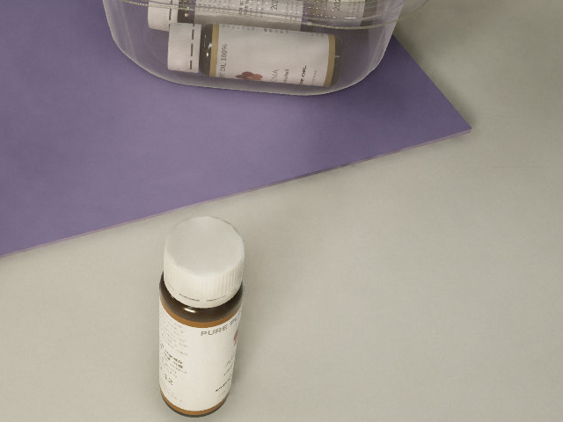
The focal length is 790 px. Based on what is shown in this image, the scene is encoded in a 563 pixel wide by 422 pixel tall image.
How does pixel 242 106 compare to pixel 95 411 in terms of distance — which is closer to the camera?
pixel 95 411

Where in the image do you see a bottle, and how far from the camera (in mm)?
(182,383), 243 mm

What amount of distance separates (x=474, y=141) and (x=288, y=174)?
93mm

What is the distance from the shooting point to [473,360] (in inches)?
11.35

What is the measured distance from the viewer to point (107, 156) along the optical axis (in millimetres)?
329

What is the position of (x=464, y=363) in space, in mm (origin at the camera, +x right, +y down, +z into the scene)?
(66, 55, 287)

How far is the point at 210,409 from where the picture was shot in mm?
257

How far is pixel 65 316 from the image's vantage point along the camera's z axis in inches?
11.01

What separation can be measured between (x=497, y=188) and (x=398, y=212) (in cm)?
5.0

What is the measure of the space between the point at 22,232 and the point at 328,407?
0.131 m

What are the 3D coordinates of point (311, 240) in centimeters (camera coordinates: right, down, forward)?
(1.2, 1.2, 31.6)

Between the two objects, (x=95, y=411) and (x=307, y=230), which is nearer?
(x=95, y=411)

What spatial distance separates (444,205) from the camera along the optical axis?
338 mm

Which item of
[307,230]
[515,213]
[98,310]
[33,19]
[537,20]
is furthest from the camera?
[537,20]

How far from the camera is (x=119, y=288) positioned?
290 millimetres

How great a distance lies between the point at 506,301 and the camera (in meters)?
0.308

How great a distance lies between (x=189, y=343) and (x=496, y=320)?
13.3cm

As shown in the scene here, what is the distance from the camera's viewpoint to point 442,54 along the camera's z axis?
407 mm
